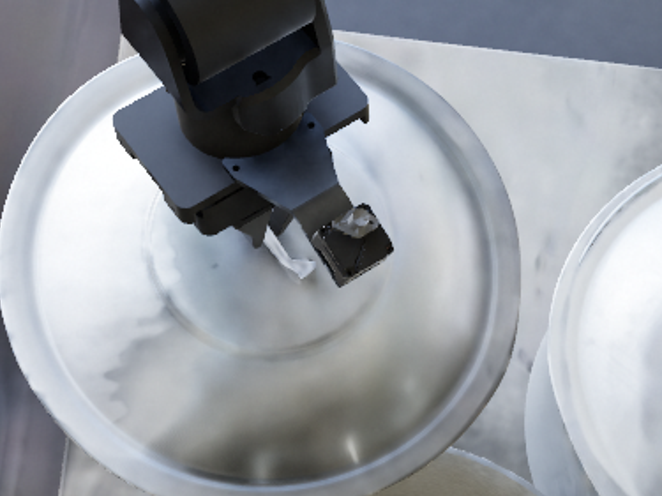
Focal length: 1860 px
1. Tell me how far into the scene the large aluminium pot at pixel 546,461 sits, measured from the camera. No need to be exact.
104cm.
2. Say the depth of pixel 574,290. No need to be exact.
100cm.
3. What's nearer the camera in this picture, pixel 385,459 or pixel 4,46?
Pixel 385,459.
